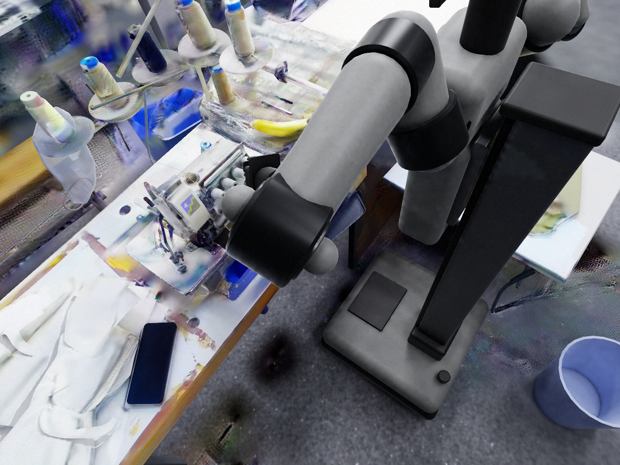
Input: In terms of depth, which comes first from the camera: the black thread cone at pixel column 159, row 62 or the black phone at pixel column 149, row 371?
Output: The black phone.
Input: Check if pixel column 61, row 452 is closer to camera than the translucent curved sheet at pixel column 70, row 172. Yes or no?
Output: Yes.
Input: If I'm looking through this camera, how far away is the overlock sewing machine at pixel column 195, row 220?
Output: Roughly 76.8 centimetres.
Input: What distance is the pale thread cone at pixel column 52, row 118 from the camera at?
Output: Roughly 80.7 centimetres.
